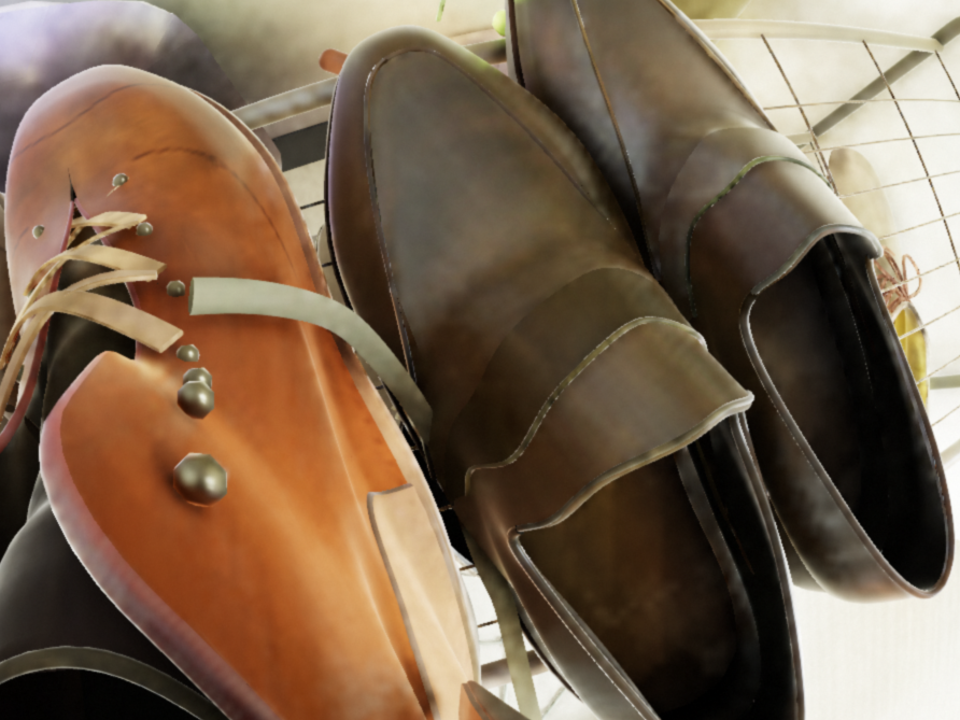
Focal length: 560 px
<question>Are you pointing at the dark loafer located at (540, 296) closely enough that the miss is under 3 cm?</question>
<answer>Nope</answer>
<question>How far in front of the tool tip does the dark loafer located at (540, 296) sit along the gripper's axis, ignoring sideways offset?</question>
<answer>8.0 cm</answer>
